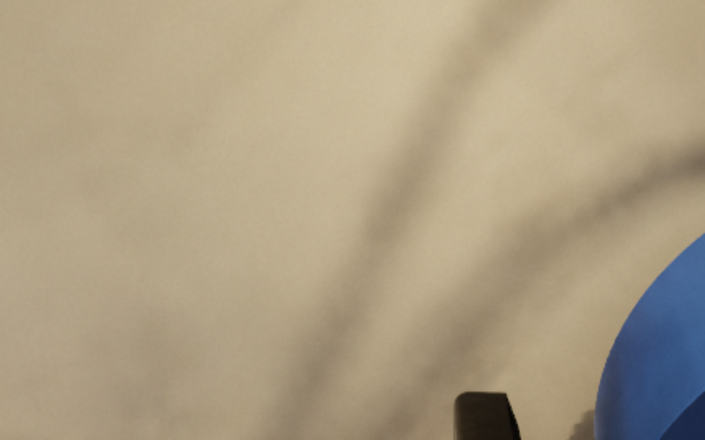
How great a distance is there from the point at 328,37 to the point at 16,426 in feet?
0.289

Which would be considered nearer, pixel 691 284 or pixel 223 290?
pixel 691 284

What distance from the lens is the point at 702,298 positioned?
149 mm

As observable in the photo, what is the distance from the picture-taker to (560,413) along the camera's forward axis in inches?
8.24

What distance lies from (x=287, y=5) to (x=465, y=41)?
33 mm

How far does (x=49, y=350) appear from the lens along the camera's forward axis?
216 millimetres

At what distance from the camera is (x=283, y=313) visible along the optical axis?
214mm

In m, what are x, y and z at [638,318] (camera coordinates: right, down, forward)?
(0.038, 0.013, 0.162)

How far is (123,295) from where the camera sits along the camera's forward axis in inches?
8.52

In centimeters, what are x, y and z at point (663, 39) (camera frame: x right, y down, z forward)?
(5.5, -3.2, 21.8)

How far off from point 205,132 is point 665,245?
8.4 cm

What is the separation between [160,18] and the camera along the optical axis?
8.79 inches

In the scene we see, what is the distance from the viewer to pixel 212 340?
21.4 cm

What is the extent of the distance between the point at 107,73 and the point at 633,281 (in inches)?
3.98

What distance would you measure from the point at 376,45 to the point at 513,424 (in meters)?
0.089

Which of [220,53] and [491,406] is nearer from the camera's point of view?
[491,406]

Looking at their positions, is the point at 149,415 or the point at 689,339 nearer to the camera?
the point at 689,339

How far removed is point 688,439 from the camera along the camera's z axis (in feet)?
0.474

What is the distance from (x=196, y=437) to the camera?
212mm

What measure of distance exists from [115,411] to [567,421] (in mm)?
78

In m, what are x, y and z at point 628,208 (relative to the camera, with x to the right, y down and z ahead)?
(0.048, -0.002, 0.214)
